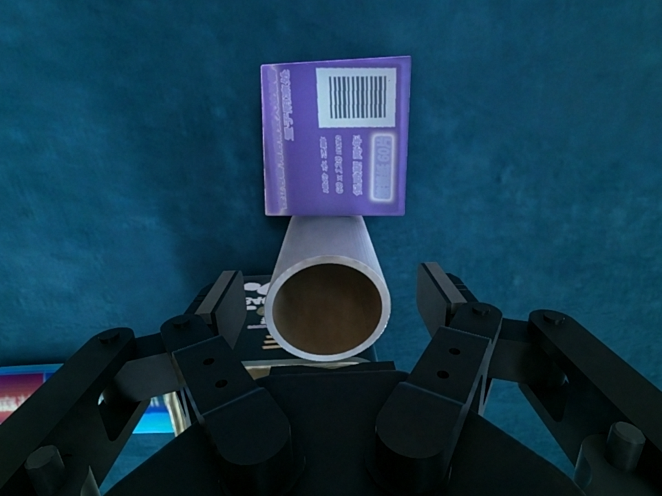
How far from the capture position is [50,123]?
0.198 metres

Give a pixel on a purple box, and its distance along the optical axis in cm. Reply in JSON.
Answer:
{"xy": [310, 159], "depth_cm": 16.2}

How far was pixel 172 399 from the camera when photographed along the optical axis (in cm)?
15.4

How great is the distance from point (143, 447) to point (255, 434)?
29.1cm

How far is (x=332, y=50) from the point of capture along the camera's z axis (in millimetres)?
188

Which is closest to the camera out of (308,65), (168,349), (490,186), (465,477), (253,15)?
(465,477)

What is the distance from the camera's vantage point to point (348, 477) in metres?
0.061

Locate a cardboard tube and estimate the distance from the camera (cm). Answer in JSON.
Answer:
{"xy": [323, 314], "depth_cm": 16.9}

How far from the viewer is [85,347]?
9.8 cm

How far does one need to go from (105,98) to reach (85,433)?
0.179 m

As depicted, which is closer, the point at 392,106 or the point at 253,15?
the point at 392,106

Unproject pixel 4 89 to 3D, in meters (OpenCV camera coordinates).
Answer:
(-0.175, -0.085, 0.192)

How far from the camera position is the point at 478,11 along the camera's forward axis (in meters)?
0.183

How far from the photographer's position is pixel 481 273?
0.770 feet

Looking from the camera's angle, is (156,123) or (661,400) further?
(156,123)

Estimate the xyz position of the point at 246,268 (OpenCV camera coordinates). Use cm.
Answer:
(-5.4, 1.4, 23.1)

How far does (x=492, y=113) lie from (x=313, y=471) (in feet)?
0.660

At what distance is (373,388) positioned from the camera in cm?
8.0

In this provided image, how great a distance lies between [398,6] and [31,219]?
24.2 cm
